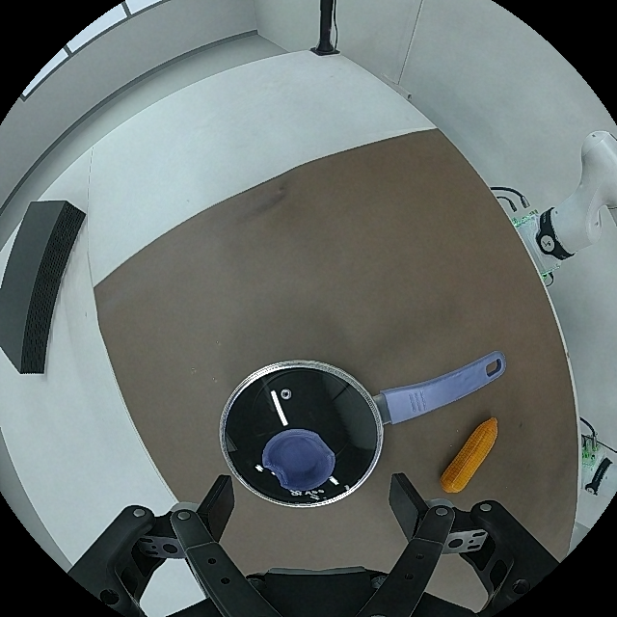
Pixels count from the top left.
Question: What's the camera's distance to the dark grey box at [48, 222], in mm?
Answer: 294 mm

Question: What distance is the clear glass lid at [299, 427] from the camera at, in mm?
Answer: 212 mm

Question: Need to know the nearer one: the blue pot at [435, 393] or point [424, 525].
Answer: Point [424, 525]

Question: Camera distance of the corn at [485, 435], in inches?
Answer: 10.7 in

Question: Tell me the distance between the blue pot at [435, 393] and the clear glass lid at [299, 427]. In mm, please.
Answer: 147 mm

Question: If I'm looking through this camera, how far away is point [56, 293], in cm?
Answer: 33.9 cm

